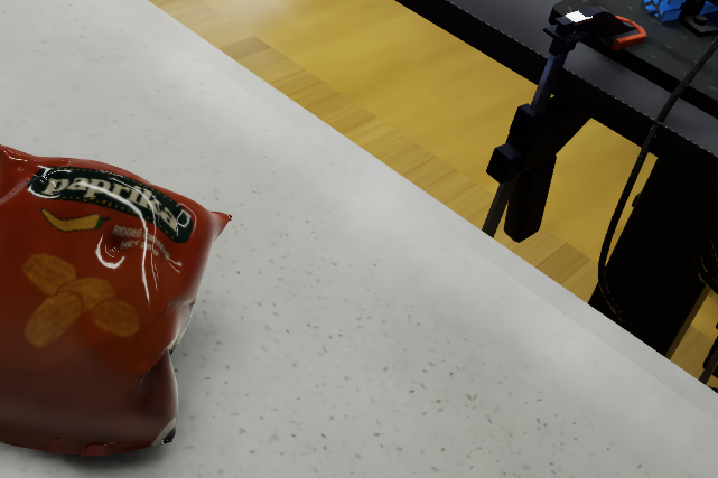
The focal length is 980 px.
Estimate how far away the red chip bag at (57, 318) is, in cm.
44.0
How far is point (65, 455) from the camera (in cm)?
42.5
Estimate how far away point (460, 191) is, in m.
2.05
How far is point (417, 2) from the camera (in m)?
0.80
